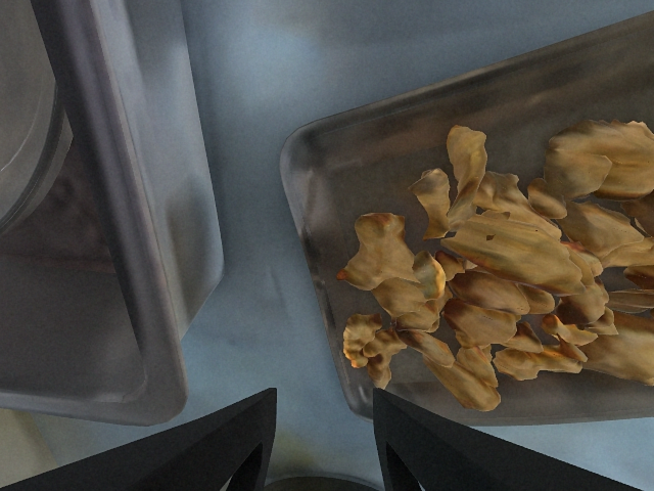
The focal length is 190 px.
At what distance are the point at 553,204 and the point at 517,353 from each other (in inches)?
4.44

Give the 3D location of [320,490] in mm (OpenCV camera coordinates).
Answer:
(-7, 275, 218)

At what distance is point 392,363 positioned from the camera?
177mm

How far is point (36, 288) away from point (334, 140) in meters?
0.254

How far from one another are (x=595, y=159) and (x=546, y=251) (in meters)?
0.081

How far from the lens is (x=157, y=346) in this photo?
0.080 m

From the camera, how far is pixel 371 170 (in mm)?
136

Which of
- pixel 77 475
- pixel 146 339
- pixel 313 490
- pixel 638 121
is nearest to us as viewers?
pixel 77 475

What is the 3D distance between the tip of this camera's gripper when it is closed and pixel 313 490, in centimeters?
26.8

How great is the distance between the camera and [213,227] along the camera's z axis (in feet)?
0.474

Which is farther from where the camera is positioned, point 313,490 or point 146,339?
point 313,490

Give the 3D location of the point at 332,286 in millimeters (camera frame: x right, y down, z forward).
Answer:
(4, 31, 146)

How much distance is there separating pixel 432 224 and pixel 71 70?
158 millimetres

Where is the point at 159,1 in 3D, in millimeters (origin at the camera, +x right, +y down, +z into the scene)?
(-87, -127, 101)

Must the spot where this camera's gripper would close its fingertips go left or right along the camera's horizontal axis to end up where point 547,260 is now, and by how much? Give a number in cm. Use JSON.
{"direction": "right", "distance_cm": 10.2}

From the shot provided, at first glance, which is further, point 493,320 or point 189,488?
point 493,320

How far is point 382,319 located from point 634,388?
18.9 centimetres

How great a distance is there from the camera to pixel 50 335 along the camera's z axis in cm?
11.9

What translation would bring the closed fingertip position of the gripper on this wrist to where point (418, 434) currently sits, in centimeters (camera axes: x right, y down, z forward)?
(1.8, -2.2, -3.1)

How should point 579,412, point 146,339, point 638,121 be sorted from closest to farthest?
point 146,339 < point 638,121 < point 579,412

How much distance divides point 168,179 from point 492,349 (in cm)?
25.9

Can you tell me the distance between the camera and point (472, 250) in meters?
0.111

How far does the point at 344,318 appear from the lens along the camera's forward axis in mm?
156

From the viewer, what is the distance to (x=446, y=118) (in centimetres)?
11.3

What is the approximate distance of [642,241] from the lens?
0.387 ft

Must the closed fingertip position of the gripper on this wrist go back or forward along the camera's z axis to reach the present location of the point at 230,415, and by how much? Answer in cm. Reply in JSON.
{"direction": "back", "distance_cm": 2.8}

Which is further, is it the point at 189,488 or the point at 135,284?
the point at 135,284
